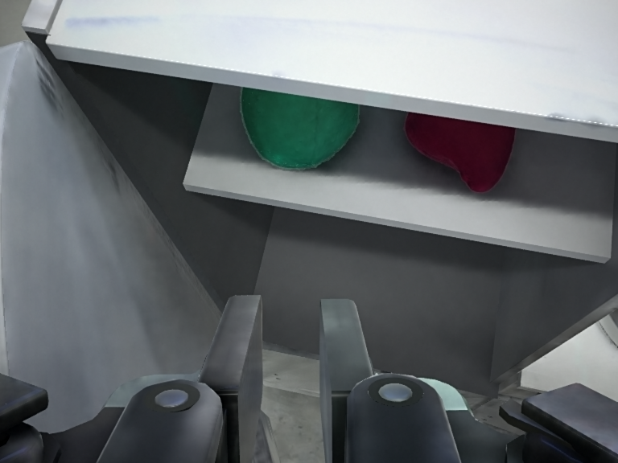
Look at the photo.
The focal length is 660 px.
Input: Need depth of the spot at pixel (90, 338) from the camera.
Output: 0.182 m.
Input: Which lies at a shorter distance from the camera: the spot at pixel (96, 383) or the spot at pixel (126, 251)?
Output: The spot at pixel (96, 383).
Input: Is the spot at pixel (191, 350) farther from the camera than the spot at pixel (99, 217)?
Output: Yes.
